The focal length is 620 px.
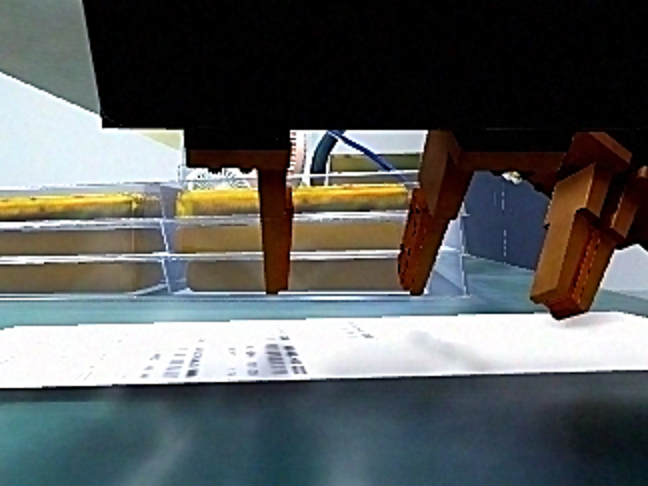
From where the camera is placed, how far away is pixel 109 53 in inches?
5.11

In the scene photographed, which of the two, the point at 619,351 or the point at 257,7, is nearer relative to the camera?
the point at 257,7

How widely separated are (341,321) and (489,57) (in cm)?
12.8

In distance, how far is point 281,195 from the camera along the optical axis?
175mm

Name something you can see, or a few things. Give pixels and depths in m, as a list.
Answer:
- white label sheet (417,357): 0.177 m
- clear plastic tray (35,213): 0.350 m

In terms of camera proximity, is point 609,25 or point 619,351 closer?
point 609,25

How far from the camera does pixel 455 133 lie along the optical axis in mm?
169

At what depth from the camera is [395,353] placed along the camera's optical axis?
7.19 inches

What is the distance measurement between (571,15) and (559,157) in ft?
0.134

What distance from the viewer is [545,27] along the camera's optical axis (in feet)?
0.452

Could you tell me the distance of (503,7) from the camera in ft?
0.437

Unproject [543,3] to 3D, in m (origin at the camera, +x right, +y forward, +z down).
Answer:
(0.045, 0.134, -0.051)

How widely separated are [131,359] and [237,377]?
39 millimetres

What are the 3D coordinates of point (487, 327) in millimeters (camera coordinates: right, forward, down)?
(55, 228, 28)

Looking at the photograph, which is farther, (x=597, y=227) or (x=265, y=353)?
(x=597, y=227)

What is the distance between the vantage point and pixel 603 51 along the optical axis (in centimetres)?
14.3

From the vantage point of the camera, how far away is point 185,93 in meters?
0.138

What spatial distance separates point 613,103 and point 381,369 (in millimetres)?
84
